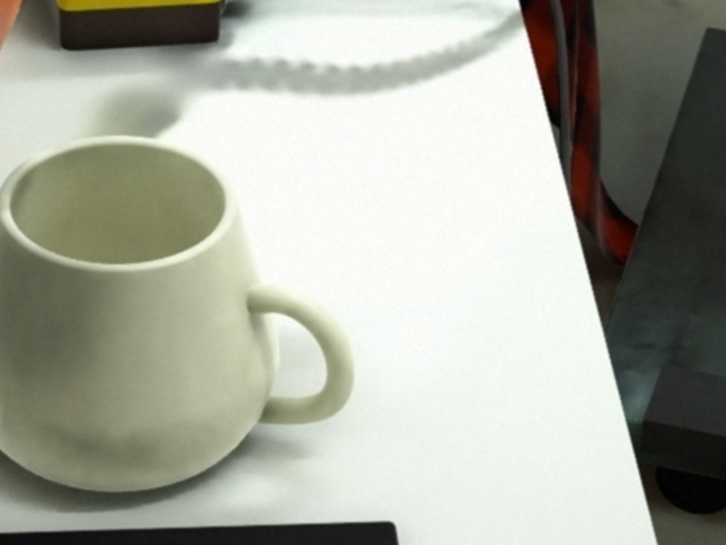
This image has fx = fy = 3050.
<question>Guess how far the cream container at pixel column 102, row 330 is from the lens.</question>
<answer>1.11 m</answer>
<question>Give me the range from the camera to point column 356, row 132.</question>
<answer>1.36 m</answer>
<question>Is the camera more than 3 m away from point column 314, row 187?</question>
<answer>nope</answer>
<question>Along the camera's depth axis, how much farther is point column 603, row 324 than point column 324, row 473?</question>
<answer>1.33 m</answer>
